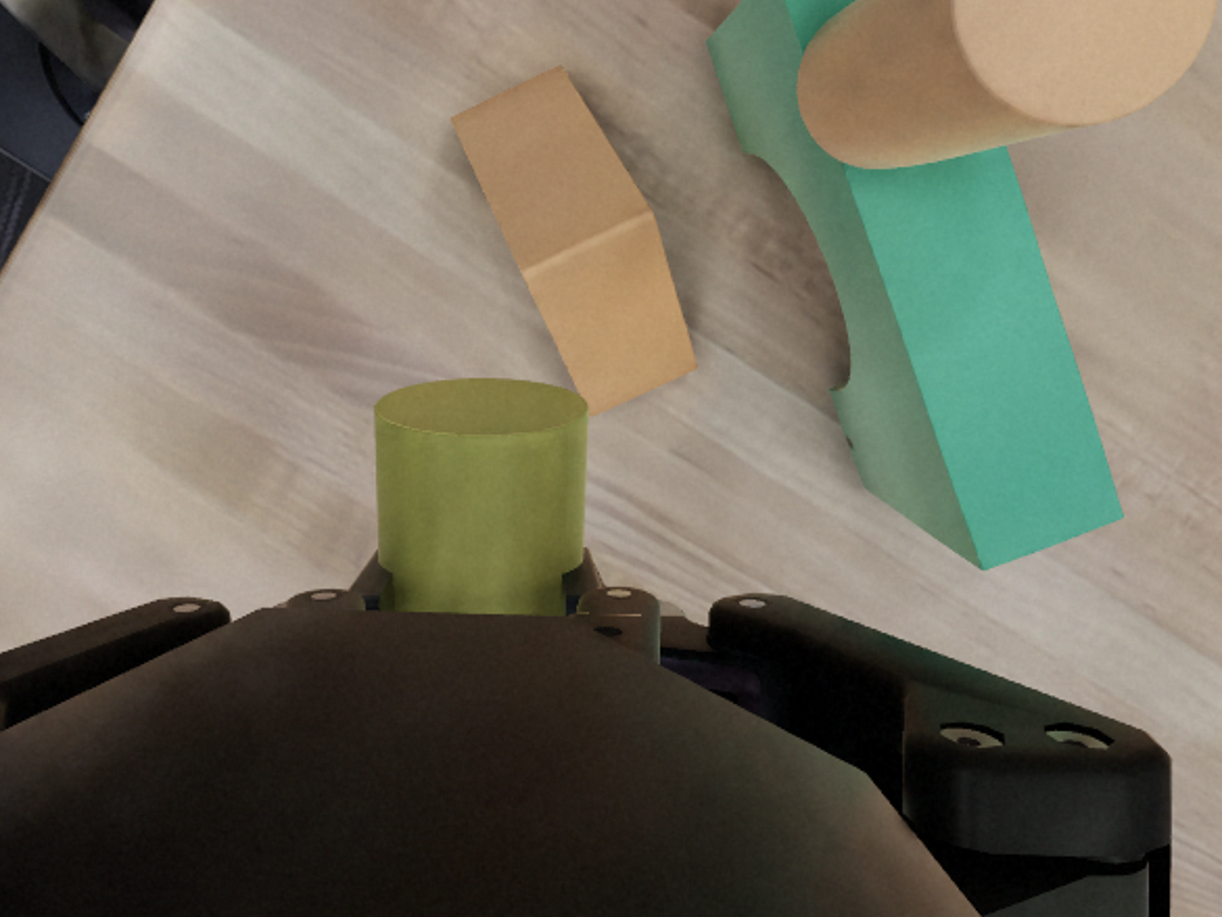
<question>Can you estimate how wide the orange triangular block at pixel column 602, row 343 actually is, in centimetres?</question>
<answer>roughly 3.7 cm</answer>
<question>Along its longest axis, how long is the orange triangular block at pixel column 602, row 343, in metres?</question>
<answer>roughly 0.102 m</answer>
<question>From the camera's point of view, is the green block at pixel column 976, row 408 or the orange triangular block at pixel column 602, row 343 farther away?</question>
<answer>the orange triangular block</answer>
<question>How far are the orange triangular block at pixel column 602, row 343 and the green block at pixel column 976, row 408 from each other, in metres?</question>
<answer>roughly 0.098 m</answer>
